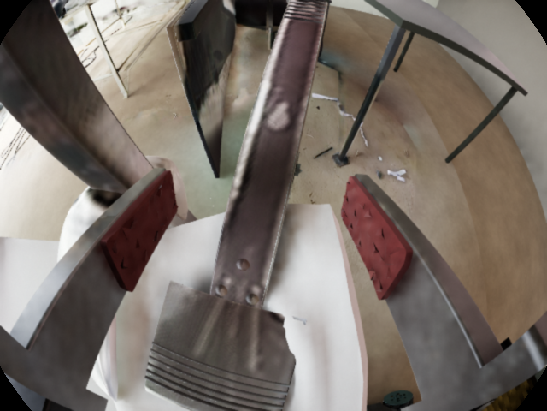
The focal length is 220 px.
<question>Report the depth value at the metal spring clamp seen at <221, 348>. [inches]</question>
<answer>About 3 in</answer>
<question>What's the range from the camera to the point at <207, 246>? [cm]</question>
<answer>About 10 cm</answer>
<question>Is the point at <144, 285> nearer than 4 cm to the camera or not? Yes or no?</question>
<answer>No</answer>
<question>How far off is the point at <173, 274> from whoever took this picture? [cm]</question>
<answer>About 10 cm</answer>
